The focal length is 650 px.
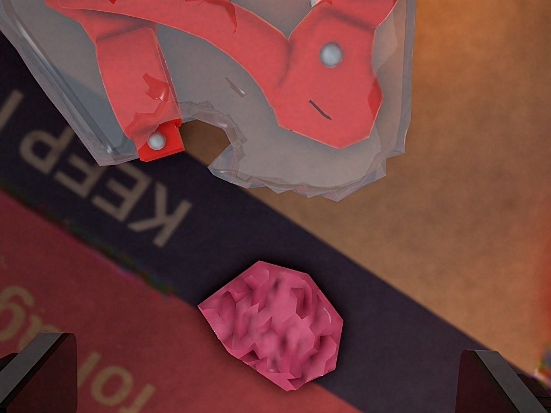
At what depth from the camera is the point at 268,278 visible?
26.2 cm

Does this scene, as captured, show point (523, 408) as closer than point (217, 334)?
Yes

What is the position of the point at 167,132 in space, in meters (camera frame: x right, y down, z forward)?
(-0.038, -0.026, 0.226)

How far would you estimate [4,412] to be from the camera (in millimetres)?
108

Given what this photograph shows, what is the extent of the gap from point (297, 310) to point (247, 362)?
0.103ft

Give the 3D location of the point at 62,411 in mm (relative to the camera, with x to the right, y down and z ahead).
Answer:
(-45, 43, 137)

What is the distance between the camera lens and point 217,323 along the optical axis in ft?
0.87

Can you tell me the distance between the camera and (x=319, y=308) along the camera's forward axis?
0.875 feet

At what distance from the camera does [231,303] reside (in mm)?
265

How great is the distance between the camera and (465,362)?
0.463 feet

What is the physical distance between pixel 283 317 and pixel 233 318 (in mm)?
20

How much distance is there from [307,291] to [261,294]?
0.062 feet

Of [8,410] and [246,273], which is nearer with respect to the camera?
[8,410]

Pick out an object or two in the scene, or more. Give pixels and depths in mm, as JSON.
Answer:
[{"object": "red bicycle component", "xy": [167, 137], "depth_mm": 226}, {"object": "pink scrap", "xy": [292, 311], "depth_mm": 262}]

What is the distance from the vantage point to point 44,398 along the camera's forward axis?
126 millimetres

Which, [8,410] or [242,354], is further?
[242,354]

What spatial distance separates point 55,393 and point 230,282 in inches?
5.39

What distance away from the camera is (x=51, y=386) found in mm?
130
